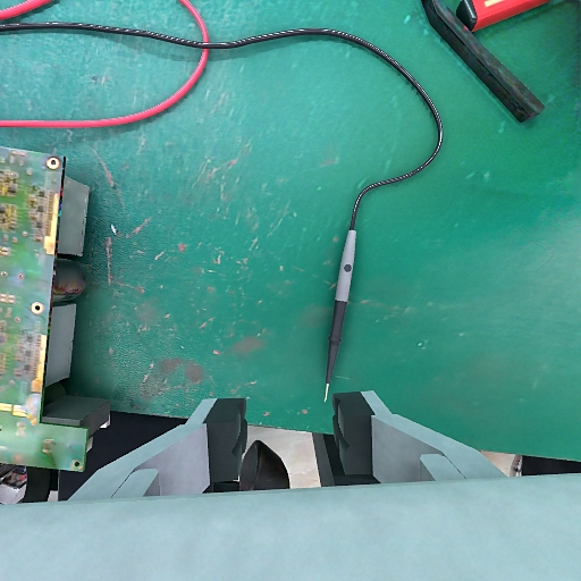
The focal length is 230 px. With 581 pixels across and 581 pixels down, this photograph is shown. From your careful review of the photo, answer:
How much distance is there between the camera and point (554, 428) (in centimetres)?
19.3

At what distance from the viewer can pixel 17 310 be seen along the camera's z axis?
141 millimetres

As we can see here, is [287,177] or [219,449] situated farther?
[287,177]

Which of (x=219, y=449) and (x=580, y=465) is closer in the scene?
(x=219, y=449)

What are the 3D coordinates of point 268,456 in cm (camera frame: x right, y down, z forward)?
(-3.3, 25.0, 34.4)

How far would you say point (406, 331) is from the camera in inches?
7.34

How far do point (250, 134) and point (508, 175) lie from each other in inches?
8.18

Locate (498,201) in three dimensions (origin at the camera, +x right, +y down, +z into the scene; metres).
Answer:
(0.167, -0.072, 0.183)

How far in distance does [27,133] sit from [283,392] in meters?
0.279

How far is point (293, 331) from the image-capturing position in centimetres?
18.4

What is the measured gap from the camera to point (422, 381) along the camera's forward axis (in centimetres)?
18.9

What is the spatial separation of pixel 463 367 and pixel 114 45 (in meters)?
0.370

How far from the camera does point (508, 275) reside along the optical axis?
0.611 feet

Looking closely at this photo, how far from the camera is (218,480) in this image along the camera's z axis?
67 mm

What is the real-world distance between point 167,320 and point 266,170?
5.57 inches

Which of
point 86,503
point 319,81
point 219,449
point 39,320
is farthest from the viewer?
point 319,81

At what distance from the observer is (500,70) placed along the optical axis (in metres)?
0.170
